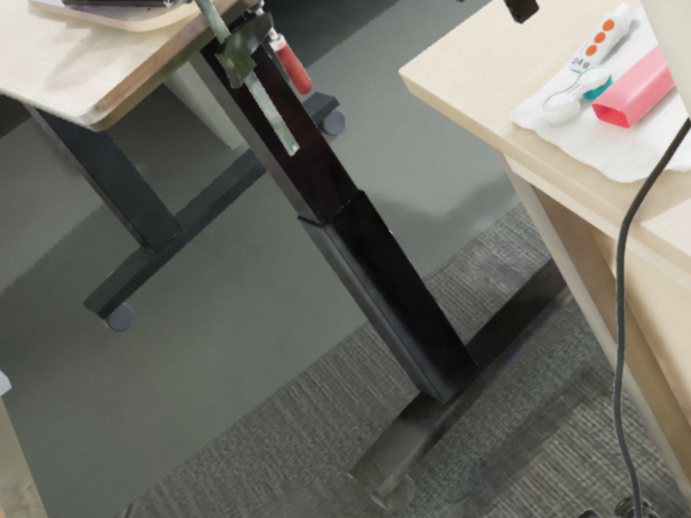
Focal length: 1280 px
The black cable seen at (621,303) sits 0.97 m from the camera.
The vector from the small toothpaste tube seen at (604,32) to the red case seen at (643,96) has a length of 0.12 m.
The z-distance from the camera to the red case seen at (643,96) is 1.01 m.
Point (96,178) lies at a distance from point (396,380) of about 0.81 m.
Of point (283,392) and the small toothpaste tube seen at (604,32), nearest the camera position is the small toothpaste tube seen at (604,32).
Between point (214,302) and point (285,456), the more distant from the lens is point (214,302).
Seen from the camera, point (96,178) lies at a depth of 2.64 m.
